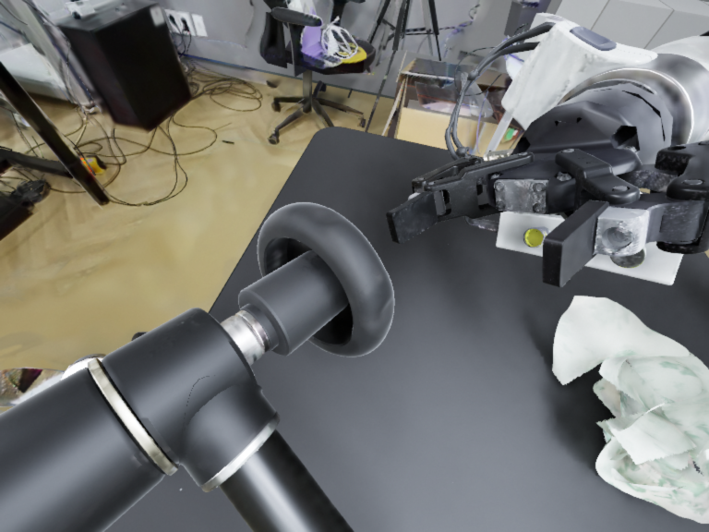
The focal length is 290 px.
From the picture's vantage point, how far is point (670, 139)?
6.94 inches

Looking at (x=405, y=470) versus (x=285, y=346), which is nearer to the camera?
(x=285, y=346)

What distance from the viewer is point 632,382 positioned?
279 millimetres

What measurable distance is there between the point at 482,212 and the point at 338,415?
0.228m

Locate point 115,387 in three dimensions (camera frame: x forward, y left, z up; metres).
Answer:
(0.068, 0.057, -0.029)

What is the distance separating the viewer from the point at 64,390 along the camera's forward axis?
0.217 feet

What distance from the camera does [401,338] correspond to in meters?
0.334

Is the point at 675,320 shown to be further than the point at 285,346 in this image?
Yes

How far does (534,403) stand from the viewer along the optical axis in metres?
0.306

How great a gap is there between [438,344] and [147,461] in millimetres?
307

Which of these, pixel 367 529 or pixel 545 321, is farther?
pixel 545 321

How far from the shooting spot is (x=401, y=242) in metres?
0.185

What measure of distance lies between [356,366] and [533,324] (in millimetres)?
231

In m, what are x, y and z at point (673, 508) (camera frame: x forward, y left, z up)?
(0.238, -0.267, -0.203)

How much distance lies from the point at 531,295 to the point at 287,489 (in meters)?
0.401

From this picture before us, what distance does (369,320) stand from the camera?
4.03 inches

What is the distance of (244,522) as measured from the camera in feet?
0.761

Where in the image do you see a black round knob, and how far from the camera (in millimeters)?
(300, 274), 109 millimeters
